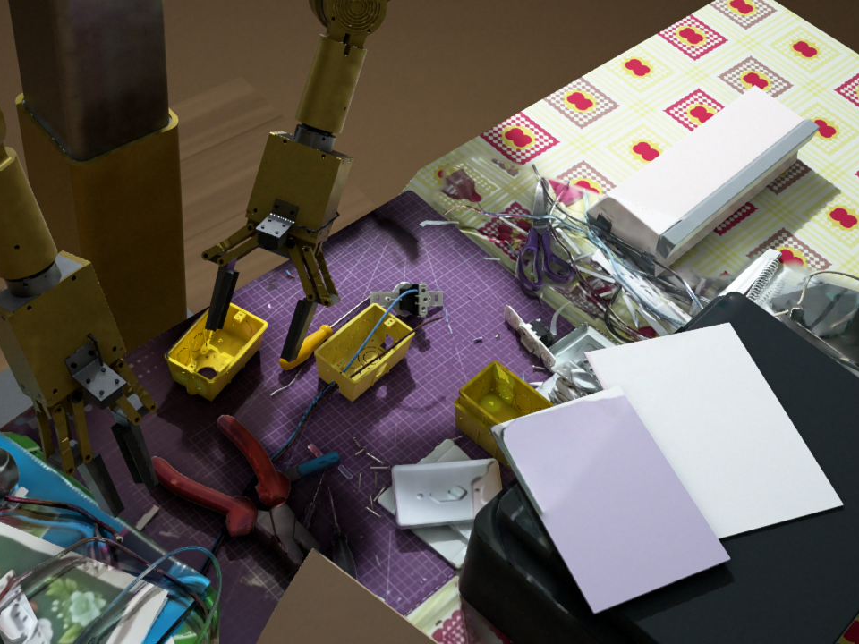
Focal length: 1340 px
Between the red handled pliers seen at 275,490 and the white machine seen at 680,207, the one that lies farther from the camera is the white machine.
